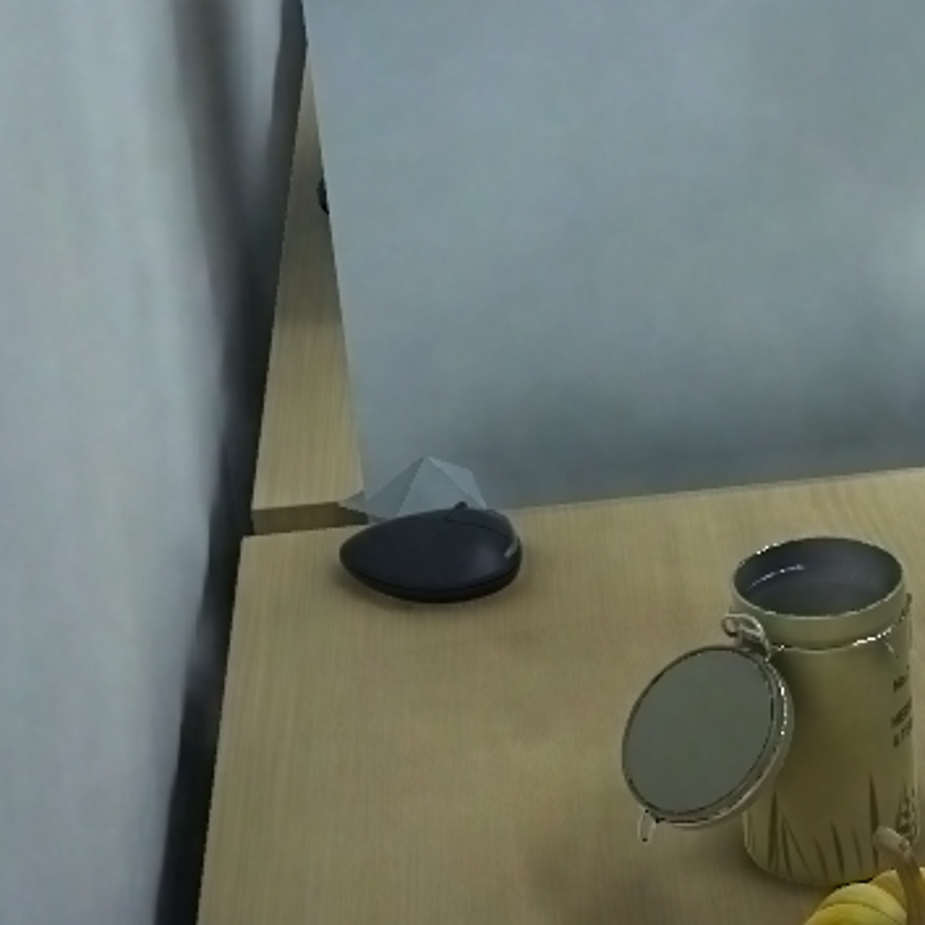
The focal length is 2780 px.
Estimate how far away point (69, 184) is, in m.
1.45
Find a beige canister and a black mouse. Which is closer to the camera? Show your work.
Beige canister: pixel (806, 698), depth ≈ 134.5 cm
Black mouse: pixel (440, 547), depth ≈ 168.1 cm
Comparison: 134.5 < 168.1
Closer to the camera: beige canister
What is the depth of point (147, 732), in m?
1.53
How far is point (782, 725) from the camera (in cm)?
130.9
